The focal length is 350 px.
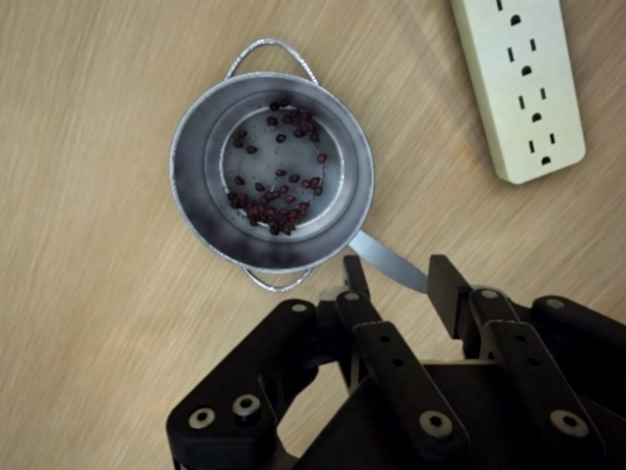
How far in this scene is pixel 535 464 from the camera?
0.07 meters

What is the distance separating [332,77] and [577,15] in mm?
158

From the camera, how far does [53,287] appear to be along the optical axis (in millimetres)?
315

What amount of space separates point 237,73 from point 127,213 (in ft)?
0.47

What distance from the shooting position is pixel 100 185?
279 millimetres

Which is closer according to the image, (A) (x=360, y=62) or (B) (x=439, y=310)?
(B) (x=439, y=310)

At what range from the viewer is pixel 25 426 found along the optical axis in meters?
0.38

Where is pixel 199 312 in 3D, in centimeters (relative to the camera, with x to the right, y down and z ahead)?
(-10.2, 7.0, 31.5)

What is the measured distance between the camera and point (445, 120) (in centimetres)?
24.7

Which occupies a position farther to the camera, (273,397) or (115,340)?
(115,340)

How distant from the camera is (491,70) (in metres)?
0.21

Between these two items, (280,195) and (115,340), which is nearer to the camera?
(280,195)

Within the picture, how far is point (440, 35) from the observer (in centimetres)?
23.0

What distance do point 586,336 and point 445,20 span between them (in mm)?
209

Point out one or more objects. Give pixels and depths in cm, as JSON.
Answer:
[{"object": "white power strip", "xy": [524, 57], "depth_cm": 21.2}, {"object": "dark red beans", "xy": [285, 226], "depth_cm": 26.9}, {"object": "silver pot", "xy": [199, 154], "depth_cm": 24.3}]

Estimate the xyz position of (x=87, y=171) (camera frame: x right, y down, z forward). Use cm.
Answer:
(-17.7, -5.0, 27.6)

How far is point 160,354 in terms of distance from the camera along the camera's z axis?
0.33m

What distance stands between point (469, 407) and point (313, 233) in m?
0.20
